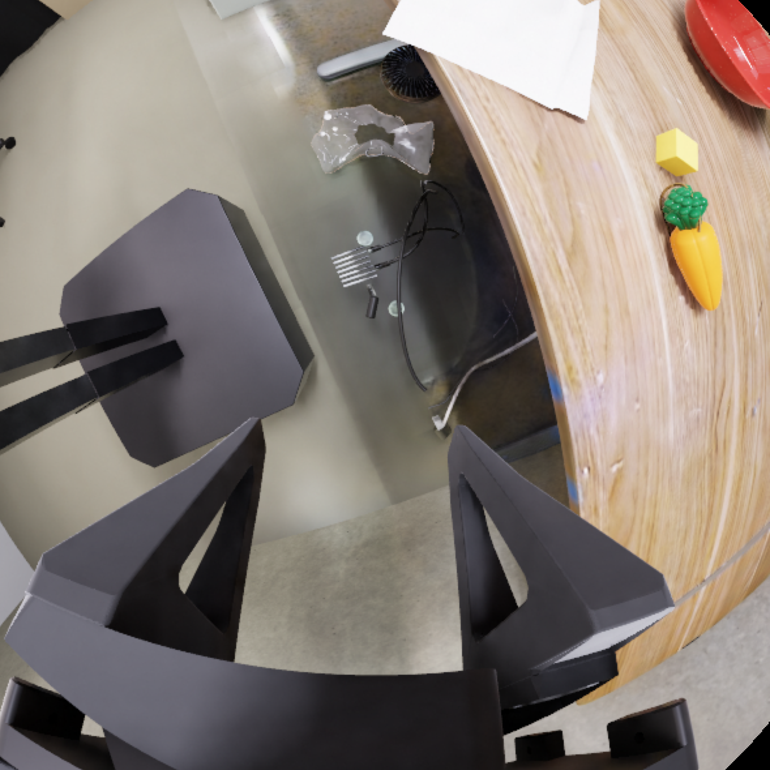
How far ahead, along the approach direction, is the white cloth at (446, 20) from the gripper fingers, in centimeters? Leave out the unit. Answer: 20.0
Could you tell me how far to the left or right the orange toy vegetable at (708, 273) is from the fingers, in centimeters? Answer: right by 25.6
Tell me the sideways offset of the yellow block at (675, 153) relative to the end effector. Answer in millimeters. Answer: right by 232
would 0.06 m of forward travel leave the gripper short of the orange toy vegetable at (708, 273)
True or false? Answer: true
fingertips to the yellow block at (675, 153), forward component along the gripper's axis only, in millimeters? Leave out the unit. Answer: 155
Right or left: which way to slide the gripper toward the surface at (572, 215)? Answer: right
